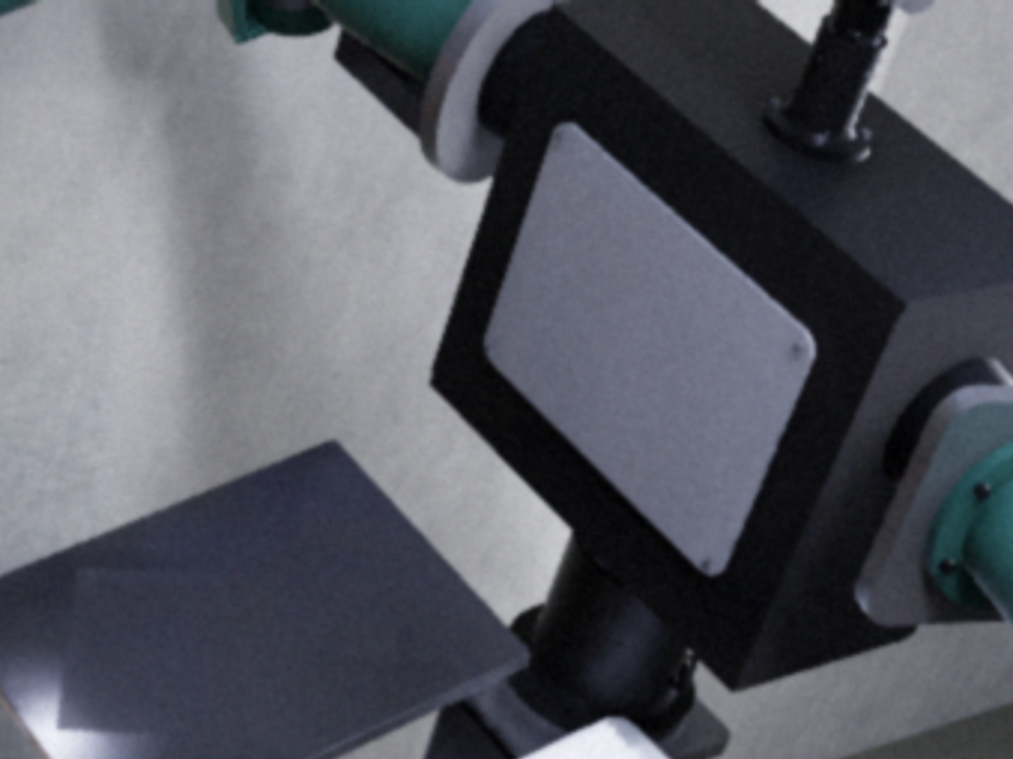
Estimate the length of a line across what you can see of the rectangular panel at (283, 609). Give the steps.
Real size ≈ 27.9 cm
Opposite edges: (24, 734), (427, 540)
Size in pixels = √((427 - 24)² + (734 - 540)²) = 447 px
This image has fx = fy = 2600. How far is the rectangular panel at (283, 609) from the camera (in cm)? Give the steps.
Distance = focal length · real size / size in pixels = 2600 · 27.9 / 447 = 162.3 cm
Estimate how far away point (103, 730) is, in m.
1.473
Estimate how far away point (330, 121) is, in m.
2.160
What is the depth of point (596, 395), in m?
1.576
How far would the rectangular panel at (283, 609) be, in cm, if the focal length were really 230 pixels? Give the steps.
Distance = focal length · real size / size in pixels = 230 · 27.9 / 447 = 14.4 cm
